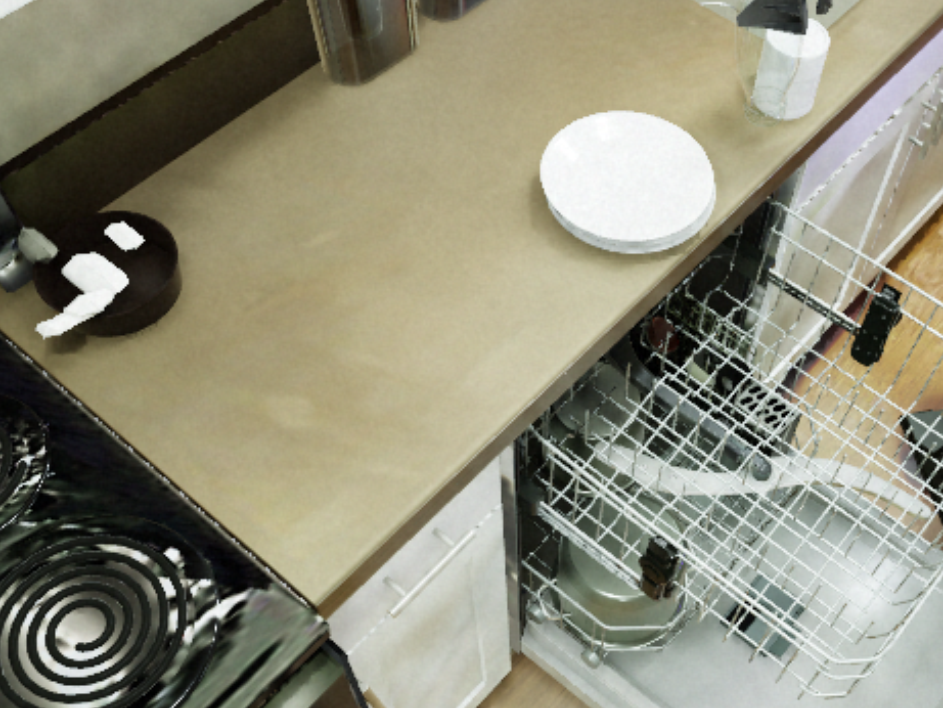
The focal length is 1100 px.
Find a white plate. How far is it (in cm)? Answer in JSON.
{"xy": [588, 183], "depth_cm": 130.1}
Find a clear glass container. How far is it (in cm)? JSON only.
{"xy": [776, 68], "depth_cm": 123.4}
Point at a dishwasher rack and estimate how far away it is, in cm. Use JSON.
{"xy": [626, 463], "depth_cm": 154.9}
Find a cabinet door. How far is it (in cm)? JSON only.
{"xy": [860, 195], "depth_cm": 187.3}
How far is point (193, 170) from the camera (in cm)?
132.6
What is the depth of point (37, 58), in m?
1.135
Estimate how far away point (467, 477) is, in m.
1.157
